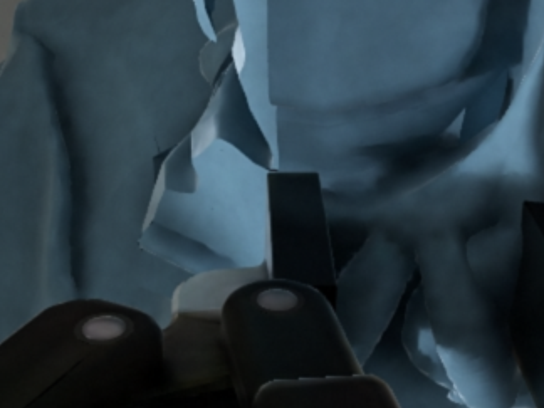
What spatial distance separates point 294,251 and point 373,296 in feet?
0.074

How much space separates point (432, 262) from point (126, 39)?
4.71 inches

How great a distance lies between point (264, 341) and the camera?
113 mm

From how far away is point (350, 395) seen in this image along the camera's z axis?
0.097m

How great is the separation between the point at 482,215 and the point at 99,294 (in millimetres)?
103

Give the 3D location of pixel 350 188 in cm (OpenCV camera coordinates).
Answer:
(1.2, -0.2, 17.5)

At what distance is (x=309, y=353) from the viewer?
0.111 metres

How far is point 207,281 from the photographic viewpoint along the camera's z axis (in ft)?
0.449

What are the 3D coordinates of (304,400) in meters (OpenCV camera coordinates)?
(0.003, 0.017, 0.096)

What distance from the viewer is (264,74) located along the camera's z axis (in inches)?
7.00

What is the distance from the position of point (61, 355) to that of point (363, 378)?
1.21 inches

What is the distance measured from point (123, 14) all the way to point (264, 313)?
0.154 m

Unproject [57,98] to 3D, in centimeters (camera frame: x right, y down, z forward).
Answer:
(-5.0, -2.5, 26.8)

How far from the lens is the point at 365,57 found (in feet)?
0.499

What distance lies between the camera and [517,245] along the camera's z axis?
156 mm

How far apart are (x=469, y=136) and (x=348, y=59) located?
0.029m

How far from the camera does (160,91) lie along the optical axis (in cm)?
24.1

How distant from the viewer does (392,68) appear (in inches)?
6.06
